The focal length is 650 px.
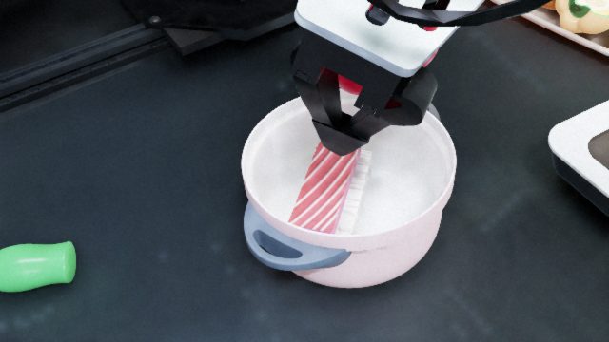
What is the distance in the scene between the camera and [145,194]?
42.2 centimetres

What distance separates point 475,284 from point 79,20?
419mm

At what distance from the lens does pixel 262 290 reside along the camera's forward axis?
0.364 metres

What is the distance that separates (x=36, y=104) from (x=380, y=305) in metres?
0.312

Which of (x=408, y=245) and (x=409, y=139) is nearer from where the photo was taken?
(x=408, y=245)

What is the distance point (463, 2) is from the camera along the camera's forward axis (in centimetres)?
21.5

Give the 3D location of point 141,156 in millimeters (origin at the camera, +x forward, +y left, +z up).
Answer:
(448, 112, 10)

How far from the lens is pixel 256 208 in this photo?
336mm

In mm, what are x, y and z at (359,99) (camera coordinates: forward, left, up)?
(211, -18, 23)

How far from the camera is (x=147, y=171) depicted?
437 mm

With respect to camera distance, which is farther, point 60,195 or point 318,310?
point 60,195

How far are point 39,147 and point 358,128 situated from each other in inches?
11.00

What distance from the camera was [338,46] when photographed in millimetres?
197

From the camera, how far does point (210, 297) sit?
0.363 m

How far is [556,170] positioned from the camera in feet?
1.291

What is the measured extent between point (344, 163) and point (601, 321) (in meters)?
0.159

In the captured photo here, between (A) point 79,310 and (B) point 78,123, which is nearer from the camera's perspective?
(A) point 79,310
